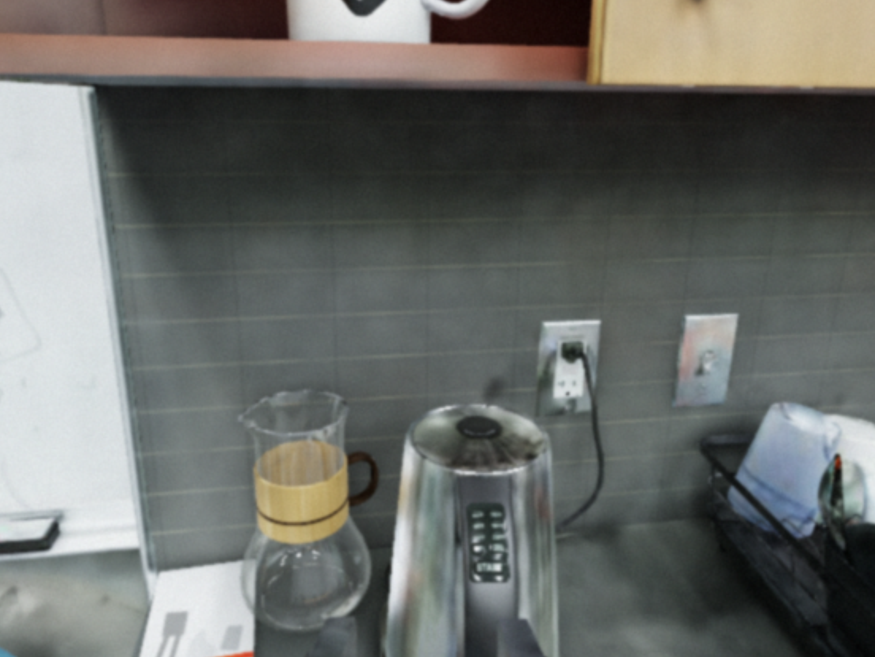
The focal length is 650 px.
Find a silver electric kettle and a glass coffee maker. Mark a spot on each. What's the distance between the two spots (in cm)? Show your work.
Silver electric kettle: at (462, 526), depth ≈ 45.0 cm
Glass coffee maker: at (297, 584), depth ≈ 61.2 cm
Offset in the image plane ≈ 18.5 cm
Depth offset = 61.2 - 45.0 = 16.2 cm
Distance = √(offset in the image plane² + depth offset²) = √(18.5² + 16.2²) = 24.6 cm
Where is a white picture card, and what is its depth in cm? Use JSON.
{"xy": [206, 597], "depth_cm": 67.4}
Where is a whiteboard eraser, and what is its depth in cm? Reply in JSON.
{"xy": [13, 532], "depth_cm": 79.5}
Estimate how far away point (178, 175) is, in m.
0.611
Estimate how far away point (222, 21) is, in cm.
57.6
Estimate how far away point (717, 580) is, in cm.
71.2
